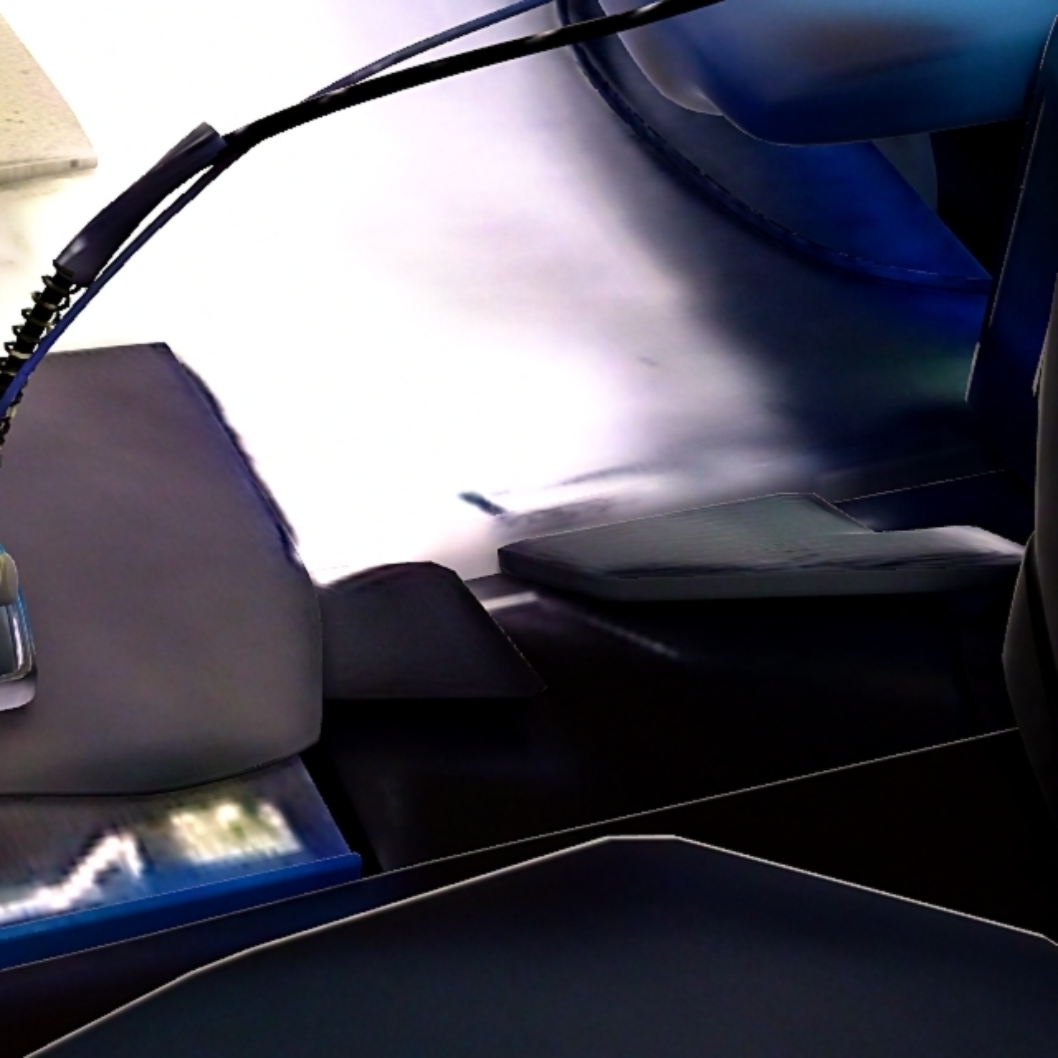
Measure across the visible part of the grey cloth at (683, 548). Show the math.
Actual size ~ 20.9 cm
Endpoints: (497, 554), (1003, 538)
Size in pixels = sqrt((1003 - 497)**2 + (554 - 538)**2) = 506 px
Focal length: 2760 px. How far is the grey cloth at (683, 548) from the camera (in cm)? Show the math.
Distance from the camera = focal length * actual size / size in pixels = 2760 * 20.9 / 506 = 114.0 cm
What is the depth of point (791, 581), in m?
1.126
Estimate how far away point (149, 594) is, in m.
1.086
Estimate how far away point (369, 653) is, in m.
1.078
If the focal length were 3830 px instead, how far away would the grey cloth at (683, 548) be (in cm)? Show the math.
Distance from the camera = focal length * actual size / size in pixels = 3830 * 20.9 / 506 = 158.2 cm
